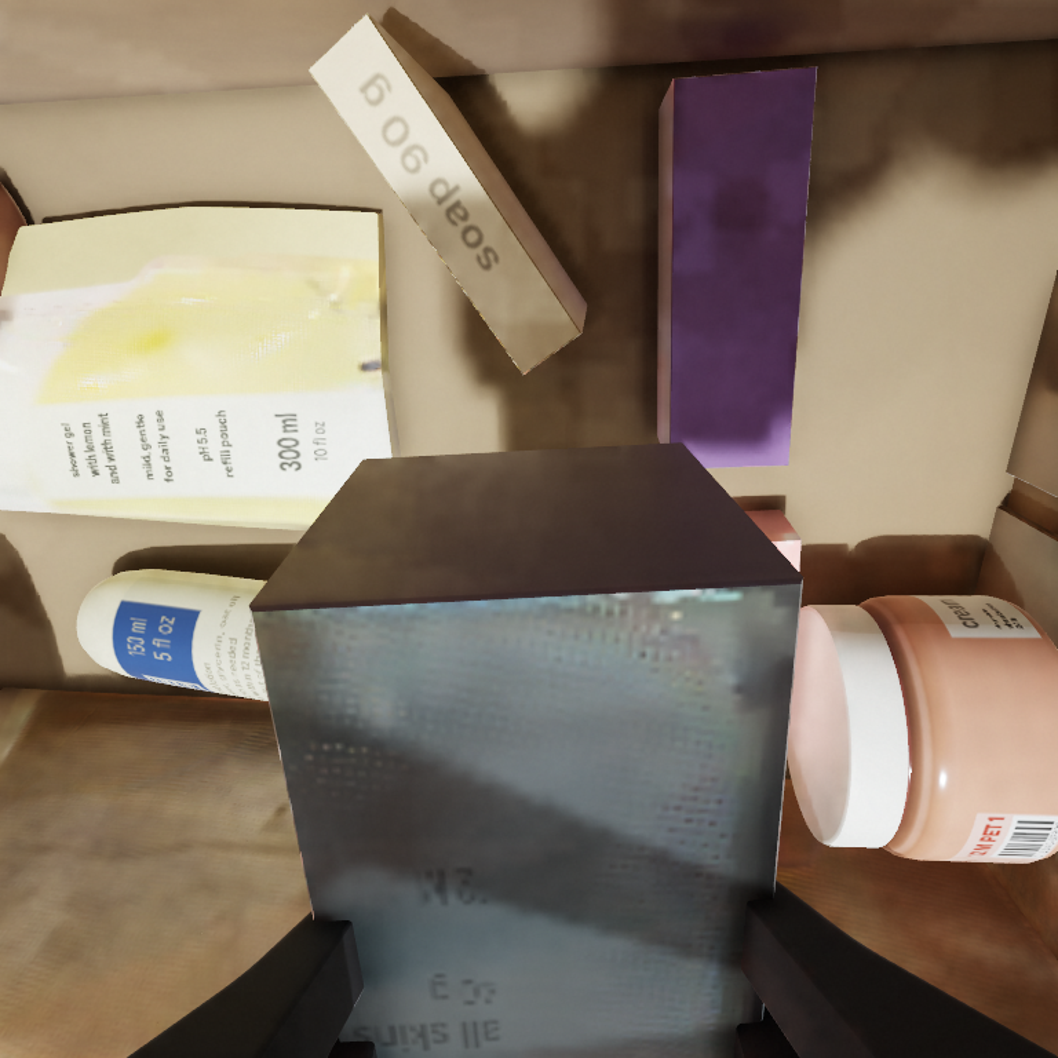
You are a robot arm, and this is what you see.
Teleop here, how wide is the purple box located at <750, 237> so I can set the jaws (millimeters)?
The estimated width of the purple box located at <750, 237> is 47 millimetres.

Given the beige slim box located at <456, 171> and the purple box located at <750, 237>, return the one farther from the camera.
Measured from the camera, the farther of the beige slim box located at <456, 171> and the purple box located at <750, 237> is the purple box.

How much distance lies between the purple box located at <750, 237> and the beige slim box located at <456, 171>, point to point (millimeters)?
A string stretched from the purple box located at <750, 237> to the beige slim box located at <456, 171> would measure 90 millimetres.

